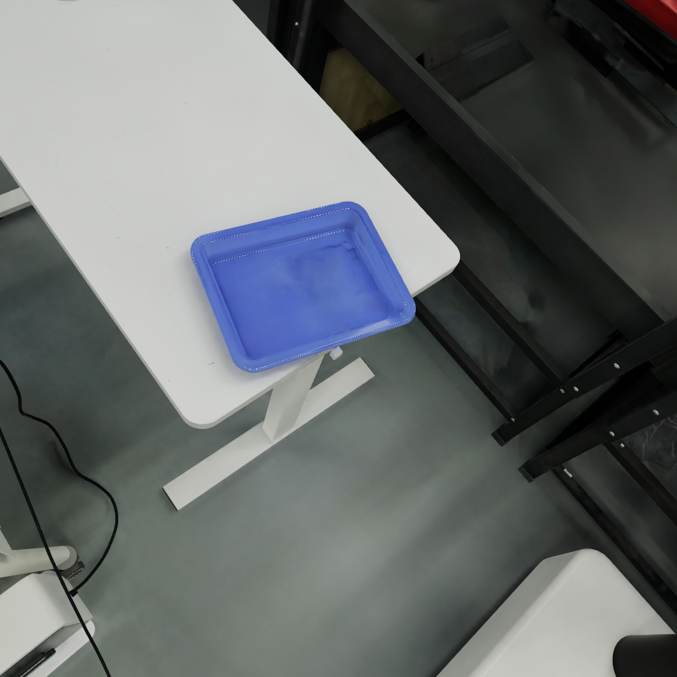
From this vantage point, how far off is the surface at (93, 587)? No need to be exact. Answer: 5ft.
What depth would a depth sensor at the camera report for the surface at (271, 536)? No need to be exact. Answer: 5ft.
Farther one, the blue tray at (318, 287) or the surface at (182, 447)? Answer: The surface at (182, 447).
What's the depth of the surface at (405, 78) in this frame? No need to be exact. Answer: 4ft.
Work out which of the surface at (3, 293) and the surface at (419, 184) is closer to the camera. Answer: The surface at (3, 293).
